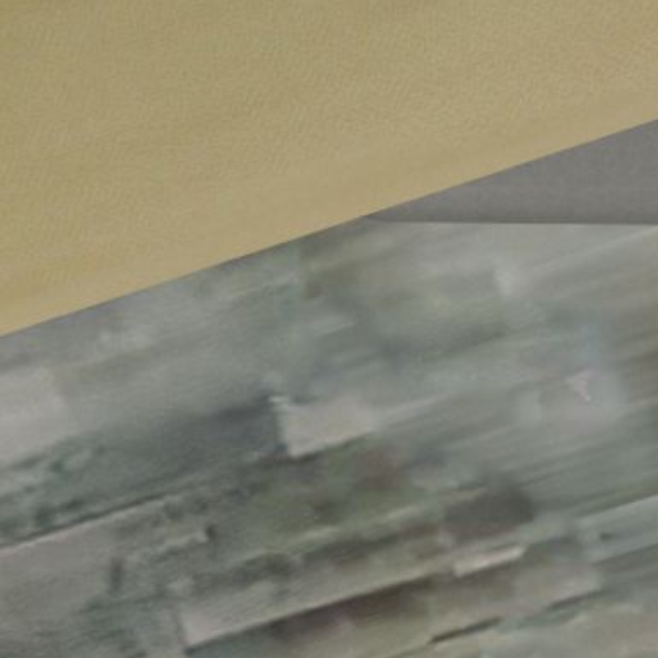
camera to the point at (x=482, y=204) distance pls
(Unit: cm)
81.7 centimeters
What is the depth value of the point at (x=508, y=173) (cm)?
80.7 centimeters
Depth of the point at (x=515, y=171) from the viewer (cm)?
80.7 centimeters
how far away is the point at (x=605, y=204) from the camera in this shot
(Unit: cm)
82.7 centimeters
Report the depth value at the point at (x=624, y=176). (Unit: cm)
81.9 centimeters
